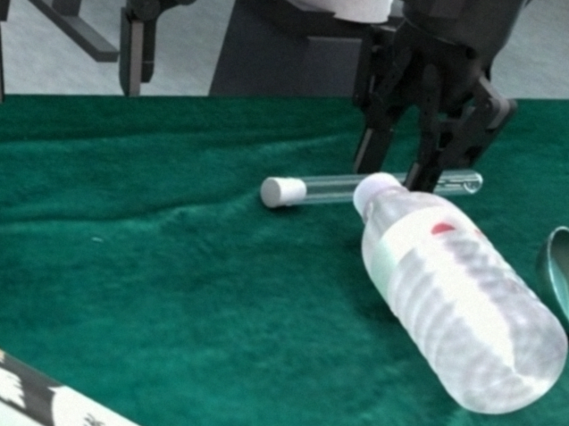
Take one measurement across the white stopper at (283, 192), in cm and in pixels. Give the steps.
Real span ≈ 2.4 cm
Opposite edges: (261, 192), (296, 192)
Span in pixels = 296 − 261 = 35 px
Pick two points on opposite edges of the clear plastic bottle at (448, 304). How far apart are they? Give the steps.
Real span ≈ 6.6 cm
Opposite edges: (411, 337), (502, 257)
Span in pixels = √((502 − 411)² + (337 − 257)²) = 121 px
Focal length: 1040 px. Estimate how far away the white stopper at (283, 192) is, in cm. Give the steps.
Distance from the camera = focal length × real span ÷ span in pixels = 1040 × 2.4 ÷ 35 = 71.3 cm
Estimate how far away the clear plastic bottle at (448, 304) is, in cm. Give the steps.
Distance from the camera = focal length × real span ÷ span in pixels = 1040 × 6.6 ÷ 121 = 56.7 cm
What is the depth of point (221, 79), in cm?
122.0
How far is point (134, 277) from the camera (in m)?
0.60
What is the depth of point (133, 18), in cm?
47.6
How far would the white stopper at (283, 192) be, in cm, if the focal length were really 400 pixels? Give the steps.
Distance from the camera = focal length × real span ÷ span in pixels = 400 × 2.4 ÷ 35 = 27.4 cm
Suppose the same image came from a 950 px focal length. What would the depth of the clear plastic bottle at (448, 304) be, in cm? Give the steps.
Distance from the camera = focal length × real span ÷ span in pixels = 950 × 6.6 ÷ 121 = 51.8 cm
